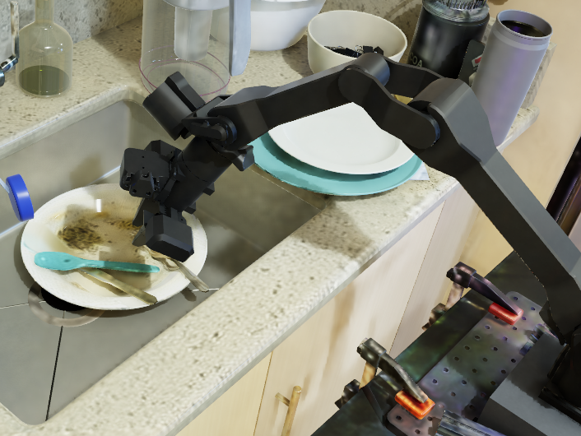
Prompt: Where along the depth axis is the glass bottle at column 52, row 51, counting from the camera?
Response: About 1.167 meters.

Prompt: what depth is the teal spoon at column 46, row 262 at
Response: The camera is 1.145 meters from the teal spoon at column 46, row 262.

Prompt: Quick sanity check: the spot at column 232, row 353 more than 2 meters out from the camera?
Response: no

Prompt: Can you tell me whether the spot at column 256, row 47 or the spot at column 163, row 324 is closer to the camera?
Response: Going with the spot at column 163, row 324.

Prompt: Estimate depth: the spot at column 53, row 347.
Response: Around 1.067 meters.

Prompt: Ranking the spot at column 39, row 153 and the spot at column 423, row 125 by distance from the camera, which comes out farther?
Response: Farther: the spot at column 39, row 153

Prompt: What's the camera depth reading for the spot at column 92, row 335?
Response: Around 1.094 meters.

